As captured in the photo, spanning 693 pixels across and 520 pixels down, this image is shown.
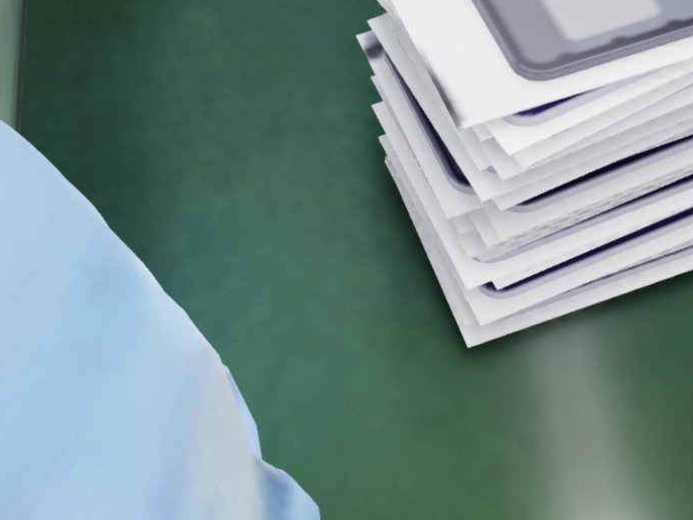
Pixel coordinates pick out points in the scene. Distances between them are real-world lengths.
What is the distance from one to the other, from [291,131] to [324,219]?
0.146 ft

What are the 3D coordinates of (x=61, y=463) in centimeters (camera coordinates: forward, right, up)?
(22.3, -4.4, -3.1)

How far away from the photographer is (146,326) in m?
0.25

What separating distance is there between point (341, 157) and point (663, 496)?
7.00 inches

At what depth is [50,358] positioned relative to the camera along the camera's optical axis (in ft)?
0.74

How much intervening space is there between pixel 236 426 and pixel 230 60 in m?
0.33

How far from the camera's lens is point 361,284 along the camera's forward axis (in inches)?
20.24

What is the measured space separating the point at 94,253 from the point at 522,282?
253 millimetres

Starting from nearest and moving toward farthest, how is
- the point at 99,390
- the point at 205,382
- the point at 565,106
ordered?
the point at 99,390 → the point at 205,382 → the point at 565,106

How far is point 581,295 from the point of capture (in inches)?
19.19

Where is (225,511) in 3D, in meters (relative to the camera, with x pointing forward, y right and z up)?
(0.265, -0.022, -0.046)

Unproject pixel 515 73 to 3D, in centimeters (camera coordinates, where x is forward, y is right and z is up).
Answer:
(40.9, 4.8, 5.4)

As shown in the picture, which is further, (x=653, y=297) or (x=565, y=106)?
(x=653, y=297)

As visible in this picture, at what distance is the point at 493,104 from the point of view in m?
0.40

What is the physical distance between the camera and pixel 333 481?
474 mm

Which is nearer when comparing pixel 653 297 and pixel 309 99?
pixel 653 297

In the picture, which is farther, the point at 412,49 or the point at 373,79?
the point at 373,79

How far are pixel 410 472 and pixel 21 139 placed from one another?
0.850 ft

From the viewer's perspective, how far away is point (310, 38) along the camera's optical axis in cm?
58.1

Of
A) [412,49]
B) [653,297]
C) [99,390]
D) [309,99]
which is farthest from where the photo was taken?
[309,99]

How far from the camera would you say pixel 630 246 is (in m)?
0.48

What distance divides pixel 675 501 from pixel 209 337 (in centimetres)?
17.0

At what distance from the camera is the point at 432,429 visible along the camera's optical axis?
1.573ft
